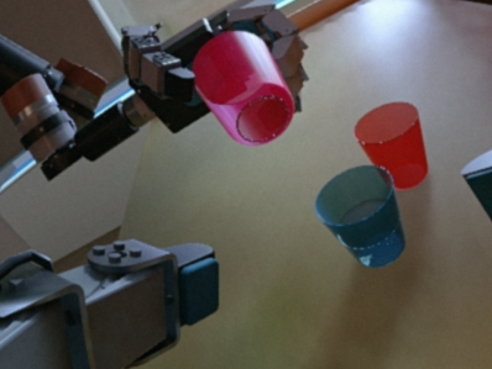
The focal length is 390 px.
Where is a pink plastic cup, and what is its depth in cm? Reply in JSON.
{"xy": [226, 80], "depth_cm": 28.9}
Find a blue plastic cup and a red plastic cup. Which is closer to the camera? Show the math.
Blue plastic cup: at (380, 230), depth ~ 32.8 cm
Red plastic cup: at (404, 141), depth ~ 39.4 cm
Compare the depths: 32.8 < 39.4
Closer: blue plastic cup
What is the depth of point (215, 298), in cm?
12.8
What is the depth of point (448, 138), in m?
0.481
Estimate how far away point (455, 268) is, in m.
0.325
